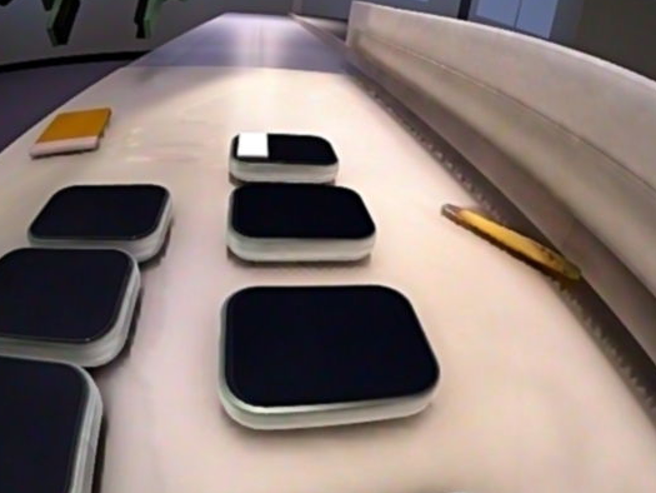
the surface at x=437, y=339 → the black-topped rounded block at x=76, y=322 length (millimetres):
93
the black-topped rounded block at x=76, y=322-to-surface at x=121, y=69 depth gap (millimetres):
271
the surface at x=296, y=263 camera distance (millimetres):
124
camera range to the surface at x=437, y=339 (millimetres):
104
